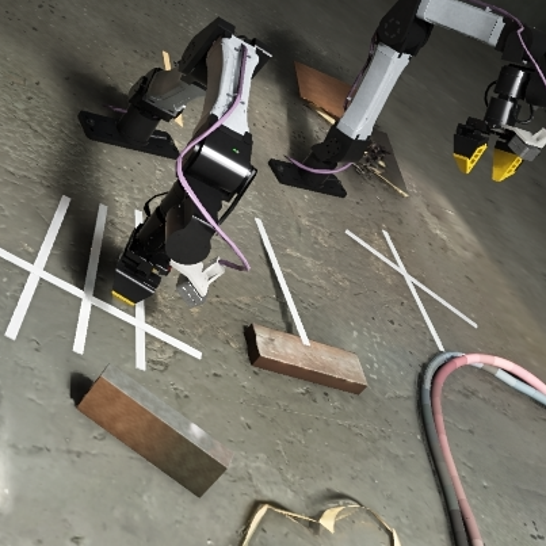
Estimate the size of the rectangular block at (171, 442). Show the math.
Actual size: about 19.1 cm
Opposite edges: (92, 385), (219, 477)
Size in pixels = sqrt((219 - 92)^2 + (477 - 385)^2) = 157 px
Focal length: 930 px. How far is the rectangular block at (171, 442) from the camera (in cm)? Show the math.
Distance = focal length * actual size / size in pixels = 930 * 19.1 / 157 = 113.1 cm
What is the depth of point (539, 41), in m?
1.644
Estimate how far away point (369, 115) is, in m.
1.870
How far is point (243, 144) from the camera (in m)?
1.185
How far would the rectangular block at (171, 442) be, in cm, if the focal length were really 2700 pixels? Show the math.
Distance = focal length * actual size / size in pixels = 2700 * 19.1 / 157 = 328.5 cm
